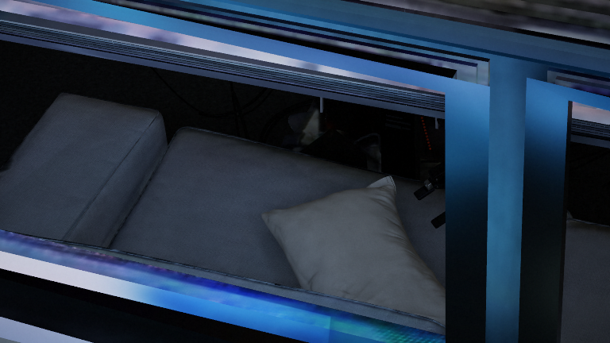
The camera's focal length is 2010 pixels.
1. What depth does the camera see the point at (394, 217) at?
4.00 m
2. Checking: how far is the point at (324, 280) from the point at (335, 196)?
0.24 m
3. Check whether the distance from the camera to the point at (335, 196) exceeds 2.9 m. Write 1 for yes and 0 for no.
1
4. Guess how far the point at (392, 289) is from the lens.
3.82 m
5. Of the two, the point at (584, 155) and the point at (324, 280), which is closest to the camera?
the point at (324, 280)
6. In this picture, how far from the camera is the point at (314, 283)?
3.85 m
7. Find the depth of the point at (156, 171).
4.30 m
